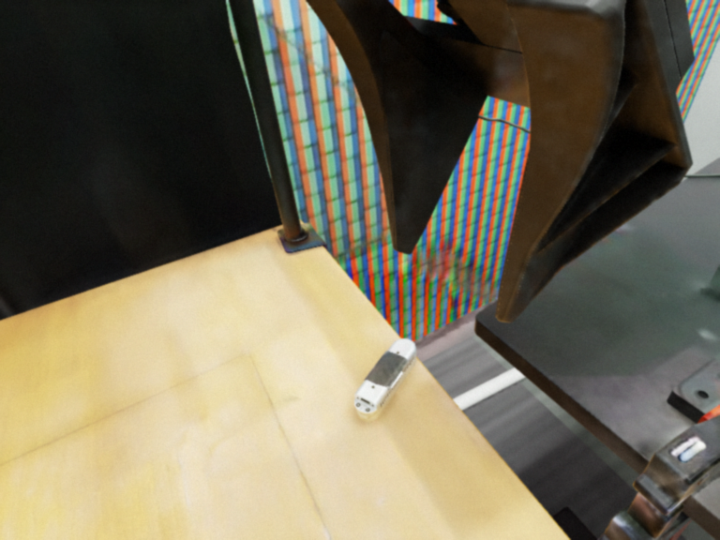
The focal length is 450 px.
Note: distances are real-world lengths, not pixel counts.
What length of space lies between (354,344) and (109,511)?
0.246m

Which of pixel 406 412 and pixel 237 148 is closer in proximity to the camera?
pixel 406 412

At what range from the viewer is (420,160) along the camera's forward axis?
187 millimetres

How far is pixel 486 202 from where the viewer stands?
1079mm

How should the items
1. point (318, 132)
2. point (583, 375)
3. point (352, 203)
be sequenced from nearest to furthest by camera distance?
point (583, 375) < point (318, 132) < point (352, 203)

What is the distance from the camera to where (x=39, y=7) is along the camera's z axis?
1.459 feet

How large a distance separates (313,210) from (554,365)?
1.923ft

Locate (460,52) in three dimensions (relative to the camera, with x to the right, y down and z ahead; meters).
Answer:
(0.037, -0.080, 0.164)

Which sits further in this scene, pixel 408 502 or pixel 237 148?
pixel 237 148

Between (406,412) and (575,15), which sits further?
(406,412)

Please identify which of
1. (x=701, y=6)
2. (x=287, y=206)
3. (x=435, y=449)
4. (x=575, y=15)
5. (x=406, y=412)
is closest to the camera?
(x=575, y=15)

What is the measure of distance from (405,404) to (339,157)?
0.522 m

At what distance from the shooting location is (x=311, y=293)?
20.72 inches

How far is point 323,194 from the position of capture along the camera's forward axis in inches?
32.52

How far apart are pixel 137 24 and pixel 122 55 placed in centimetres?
3.7

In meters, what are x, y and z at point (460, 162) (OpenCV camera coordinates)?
(0.217, -0.232, 0.960)

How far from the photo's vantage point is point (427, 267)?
43.34 inches

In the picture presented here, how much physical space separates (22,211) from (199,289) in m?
0.221

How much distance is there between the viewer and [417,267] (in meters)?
1.082

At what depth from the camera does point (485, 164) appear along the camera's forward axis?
1.002 meters

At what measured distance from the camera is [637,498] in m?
0.256

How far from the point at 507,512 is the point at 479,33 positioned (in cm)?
31.3

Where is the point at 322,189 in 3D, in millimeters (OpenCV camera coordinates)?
(-68, -148, 819)
